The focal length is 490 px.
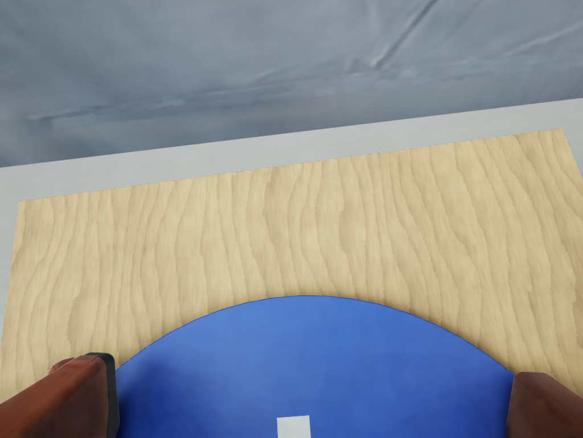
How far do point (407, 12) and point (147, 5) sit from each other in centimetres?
16.3

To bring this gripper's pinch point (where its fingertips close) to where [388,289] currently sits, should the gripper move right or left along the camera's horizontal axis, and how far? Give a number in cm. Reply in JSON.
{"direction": "right", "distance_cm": 2.2}

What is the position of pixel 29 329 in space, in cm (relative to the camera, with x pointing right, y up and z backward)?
(-7.5, -3.2, -14.0)

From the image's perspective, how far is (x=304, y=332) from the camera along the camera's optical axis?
5.05 inches

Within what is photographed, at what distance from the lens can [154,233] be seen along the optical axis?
14.9 cm

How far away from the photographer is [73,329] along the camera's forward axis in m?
0.14

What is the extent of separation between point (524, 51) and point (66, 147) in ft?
1.23

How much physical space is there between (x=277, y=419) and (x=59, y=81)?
1.032ft

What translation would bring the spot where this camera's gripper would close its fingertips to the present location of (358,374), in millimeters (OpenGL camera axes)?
(12, 3, -6)

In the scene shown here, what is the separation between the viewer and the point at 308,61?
349 mm

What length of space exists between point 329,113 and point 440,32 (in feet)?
0.36

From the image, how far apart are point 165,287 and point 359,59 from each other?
10.37 inches

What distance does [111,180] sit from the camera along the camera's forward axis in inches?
11.81

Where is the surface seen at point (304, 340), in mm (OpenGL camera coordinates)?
(4, -32, -128)

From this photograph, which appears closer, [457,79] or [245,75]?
[245,75]

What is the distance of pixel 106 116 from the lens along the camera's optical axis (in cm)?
38.4

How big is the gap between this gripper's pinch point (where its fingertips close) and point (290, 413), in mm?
9

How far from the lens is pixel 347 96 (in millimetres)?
390

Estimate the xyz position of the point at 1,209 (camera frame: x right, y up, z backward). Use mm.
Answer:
(-177, 6, -298)

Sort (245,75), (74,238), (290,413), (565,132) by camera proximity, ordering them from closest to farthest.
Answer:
(290,413) < (74,238) < (565,132) < (245,75)

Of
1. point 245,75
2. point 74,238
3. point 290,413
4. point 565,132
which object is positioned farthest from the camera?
point 245,75

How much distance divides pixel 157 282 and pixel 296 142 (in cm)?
17.7

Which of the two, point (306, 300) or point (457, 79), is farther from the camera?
point (457, 79)

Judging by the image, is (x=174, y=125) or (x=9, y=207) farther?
(x=174, y=125)

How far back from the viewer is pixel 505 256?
137 mm

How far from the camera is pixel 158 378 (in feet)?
0.41
